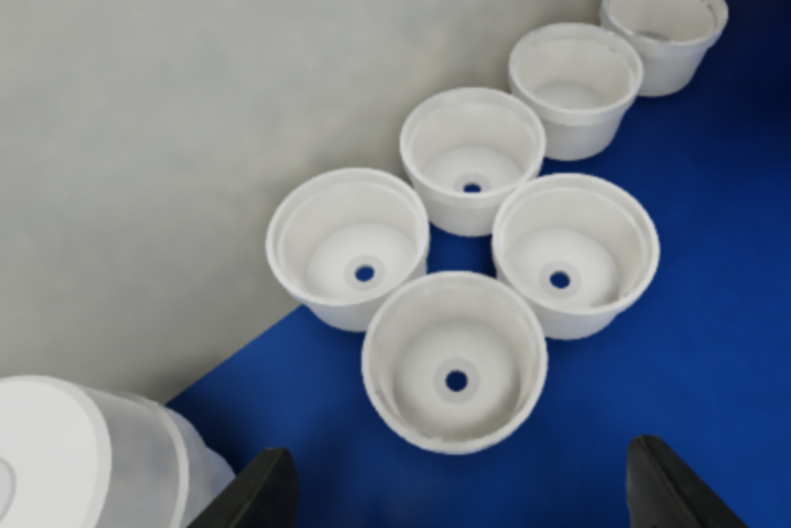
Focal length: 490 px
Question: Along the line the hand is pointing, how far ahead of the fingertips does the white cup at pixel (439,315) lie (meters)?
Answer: about 0.066 metres

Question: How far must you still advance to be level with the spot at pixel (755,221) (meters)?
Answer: about 0.103 metres

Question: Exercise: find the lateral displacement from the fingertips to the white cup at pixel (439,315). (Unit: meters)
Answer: left by 0.006 metres

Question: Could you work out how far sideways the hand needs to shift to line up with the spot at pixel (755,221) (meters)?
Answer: right by 0.114 metres

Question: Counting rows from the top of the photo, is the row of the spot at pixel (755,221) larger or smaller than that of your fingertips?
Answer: smaller

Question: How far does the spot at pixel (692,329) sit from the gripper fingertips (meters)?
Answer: about 0.106 metres

